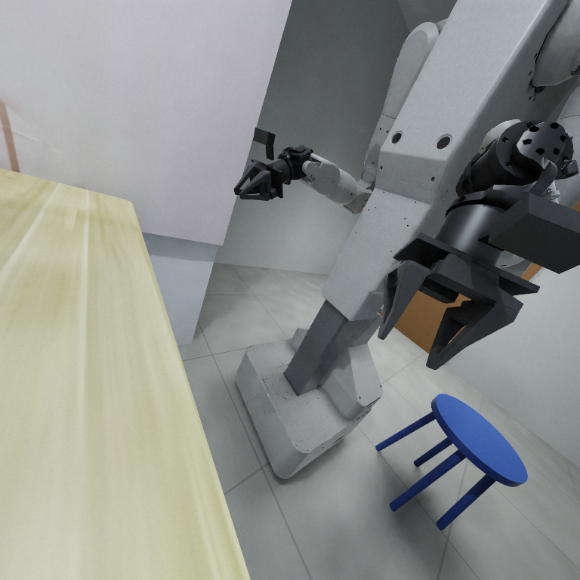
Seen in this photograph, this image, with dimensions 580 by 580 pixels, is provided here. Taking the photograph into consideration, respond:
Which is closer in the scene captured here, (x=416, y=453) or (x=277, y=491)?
(x=277, y=491)

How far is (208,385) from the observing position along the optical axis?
3.351 feet

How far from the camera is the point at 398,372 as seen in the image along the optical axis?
5.969ft

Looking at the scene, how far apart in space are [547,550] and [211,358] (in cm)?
191.8

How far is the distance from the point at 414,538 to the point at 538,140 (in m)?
1.330

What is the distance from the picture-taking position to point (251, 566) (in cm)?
60.6

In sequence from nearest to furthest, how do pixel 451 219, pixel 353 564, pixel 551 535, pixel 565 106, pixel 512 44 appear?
pixel 451 219, pixel 512 44, pixel 565 106, pixel 353 564, pixel 551 535

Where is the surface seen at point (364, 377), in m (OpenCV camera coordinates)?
(0.327, 0.387, 0.905)

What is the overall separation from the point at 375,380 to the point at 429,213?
2.442ft

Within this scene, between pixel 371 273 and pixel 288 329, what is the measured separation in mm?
1174

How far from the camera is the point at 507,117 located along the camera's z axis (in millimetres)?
472

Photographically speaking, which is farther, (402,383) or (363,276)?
(402,383)

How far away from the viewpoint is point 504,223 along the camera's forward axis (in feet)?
0.421

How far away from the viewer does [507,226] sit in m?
0.124

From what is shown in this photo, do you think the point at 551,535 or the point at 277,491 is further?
the point at 551,535

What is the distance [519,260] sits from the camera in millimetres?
384

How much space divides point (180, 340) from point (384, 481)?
4.042 feet

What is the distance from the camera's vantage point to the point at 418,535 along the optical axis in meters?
0.839

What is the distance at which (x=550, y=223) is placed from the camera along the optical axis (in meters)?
0.111

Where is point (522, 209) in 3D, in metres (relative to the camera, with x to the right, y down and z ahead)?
(0.134, -0.046, 0.119)

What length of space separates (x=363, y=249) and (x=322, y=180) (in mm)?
245

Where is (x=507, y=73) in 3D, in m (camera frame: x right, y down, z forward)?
(0.411, -0.408, 0.388)

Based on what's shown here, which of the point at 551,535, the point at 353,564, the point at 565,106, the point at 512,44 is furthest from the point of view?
the point at 551,535
